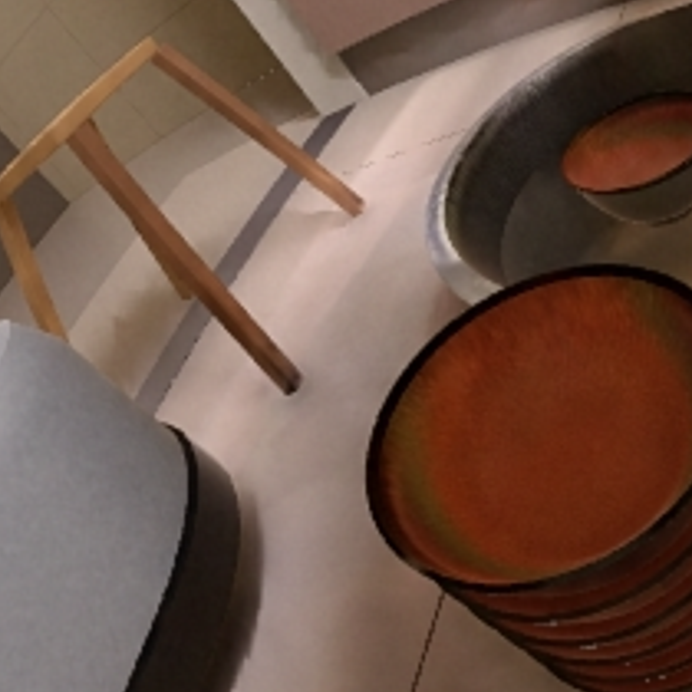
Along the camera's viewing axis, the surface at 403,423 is 24.9 cm out.
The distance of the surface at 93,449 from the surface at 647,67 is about 49.0 cm.
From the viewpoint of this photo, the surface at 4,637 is 31.7 cm away.
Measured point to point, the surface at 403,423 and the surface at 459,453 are 2.3 cm apart.
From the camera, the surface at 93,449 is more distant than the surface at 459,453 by 14.4 cm.
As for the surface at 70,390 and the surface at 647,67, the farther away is the surface at 647,67.
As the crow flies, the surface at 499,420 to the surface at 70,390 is 26.8 cm.
